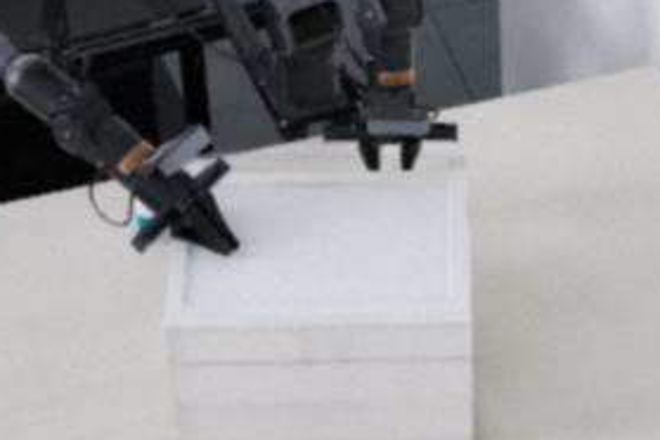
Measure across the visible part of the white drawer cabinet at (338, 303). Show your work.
Physical size ≈ 35.0 cm
Edge pixels: (165, 306), (470, 301)
Apparent size = √((470 − 165)² + (306 − 301)²) = 305 px
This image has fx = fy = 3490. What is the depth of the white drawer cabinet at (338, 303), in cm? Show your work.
Distance = focal length × physical size ÷ apparent size = 3490 × 35.0 ÷ 305 = 400.5 cm
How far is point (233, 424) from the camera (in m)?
4.131
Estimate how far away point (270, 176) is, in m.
4.181
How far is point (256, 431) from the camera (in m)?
4.141
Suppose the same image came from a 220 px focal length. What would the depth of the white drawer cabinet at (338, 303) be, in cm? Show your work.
Distance = focal length × physical size ÷ apparent size = 220 × 35.0 ÷ 305 = 25.2 cm
